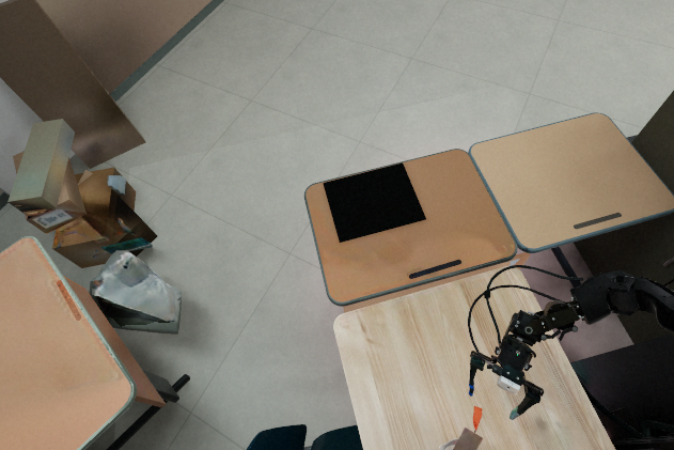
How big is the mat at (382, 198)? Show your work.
Physical size ≈ 29.8 cm
Opposite edges: (331, 212), (414, 190)
Apparent size = √((414 − 331)² + (212 − 190)²) = 86 px
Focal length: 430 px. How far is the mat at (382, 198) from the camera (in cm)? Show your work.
Depth = focal length × physical size / apparent size = 430 × 29.8 / 86 = 149.0 cm
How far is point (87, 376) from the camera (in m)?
1.221
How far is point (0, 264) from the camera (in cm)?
143.5
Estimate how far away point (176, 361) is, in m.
1.944
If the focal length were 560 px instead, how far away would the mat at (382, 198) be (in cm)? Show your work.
Depth = focal length × physical size / apparent size = 560 × 29.8 / 86 = 194.0 cm
